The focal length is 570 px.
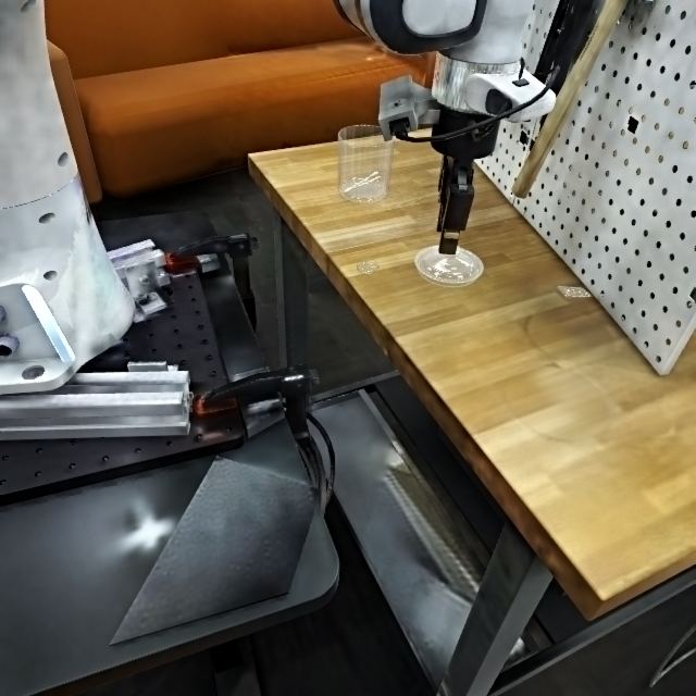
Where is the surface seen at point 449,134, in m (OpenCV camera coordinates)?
(0.094, -0.198, 0.531)

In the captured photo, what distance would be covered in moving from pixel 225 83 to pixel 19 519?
2195 millimetres

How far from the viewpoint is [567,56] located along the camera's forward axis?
0.730 m

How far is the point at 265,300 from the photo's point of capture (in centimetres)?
195.0

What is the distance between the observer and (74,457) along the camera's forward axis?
18.49 inches

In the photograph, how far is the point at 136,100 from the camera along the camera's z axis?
2.088 meters

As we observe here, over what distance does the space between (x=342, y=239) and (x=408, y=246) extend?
0.097 metres

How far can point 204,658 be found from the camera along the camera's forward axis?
1.092 metres

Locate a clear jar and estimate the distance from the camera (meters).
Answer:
[365, 149], 0.859 meters

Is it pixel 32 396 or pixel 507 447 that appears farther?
pixel 507 447

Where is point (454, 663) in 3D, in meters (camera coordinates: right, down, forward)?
(0.150, 0.446, 0.811)

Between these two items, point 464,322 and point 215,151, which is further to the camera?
point 215,151

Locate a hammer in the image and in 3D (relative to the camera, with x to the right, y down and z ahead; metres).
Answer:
(519,186), at (0.229, -0.216, 0.767)

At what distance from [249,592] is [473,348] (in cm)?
38.0

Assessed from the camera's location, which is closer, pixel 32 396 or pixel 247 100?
pixel 32 396

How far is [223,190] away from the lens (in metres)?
2.546

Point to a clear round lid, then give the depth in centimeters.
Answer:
(427, 260), 77.4 centimeters

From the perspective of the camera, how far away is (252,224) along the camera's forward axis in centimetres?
233.3

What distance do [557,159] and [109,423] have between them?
67.6 centimetres

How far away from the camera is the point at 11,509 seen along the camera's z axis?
1.475 feet
